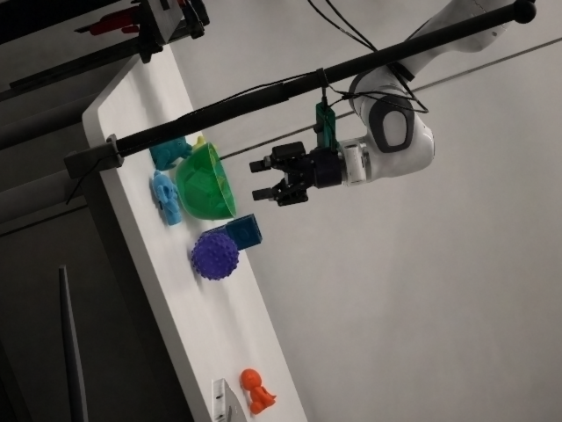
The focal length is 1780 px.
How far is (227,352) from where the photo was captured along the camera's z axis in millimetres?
3249

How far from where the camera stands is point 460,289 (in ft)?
13.197

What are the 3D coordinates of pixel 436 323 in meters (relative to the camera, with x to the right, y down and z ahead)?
(0.354, 0.256, 4.040)

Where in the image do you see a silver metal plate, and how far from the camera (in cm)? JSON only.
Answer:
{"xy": [224, 404], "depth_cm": 288.6}

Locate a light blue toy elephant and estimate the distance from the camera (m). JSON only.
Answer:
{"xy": [161, 181], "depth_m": 3.006}

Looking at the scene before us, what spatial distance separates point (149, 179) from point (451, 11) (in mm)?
650

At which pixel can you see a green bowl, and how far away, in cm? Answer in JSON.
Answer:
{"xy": [202, 184], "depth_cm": 324.9}

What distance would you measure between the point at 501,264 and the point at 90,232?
0.930 meters

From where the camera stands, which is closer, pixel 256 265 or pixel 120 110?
pixel 120 110

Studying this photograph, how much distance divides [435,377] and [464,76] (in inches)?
27.23

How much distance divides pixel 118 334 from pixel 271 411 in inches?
25.07

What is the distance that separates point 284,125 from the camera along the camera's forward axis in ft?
12.994

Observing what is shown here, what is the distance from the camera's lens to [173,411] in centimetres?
291.7

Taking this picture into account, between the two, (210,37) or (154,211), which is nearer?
(154,211)

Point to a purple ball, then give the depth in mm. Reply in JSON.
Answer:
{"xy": [216, 256], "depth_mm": 3150}

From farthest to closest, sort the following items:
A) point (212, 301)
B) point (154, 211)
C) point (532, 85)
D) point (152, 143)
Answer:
point (532, 85), point (212, 301), point (154, 211), point (152, 143)

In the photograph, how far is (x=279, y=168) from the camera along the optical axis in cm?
329.0

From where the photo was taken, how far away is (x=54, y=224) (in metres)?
4.024

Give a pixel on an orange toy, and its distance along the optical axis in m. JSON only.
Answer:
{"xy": [263, 402], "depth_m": 3.265}

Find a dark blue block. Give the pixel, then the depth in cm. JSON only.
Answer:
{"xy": [237, 228], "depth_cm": 337.6}

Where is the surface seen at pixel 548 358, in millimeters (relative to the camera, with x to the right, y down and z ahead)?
(608, 334, 4048)

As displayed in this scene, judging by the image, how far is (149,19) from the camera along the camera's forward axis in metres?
2.953

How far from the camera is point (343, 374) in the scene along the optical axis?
4072 mm
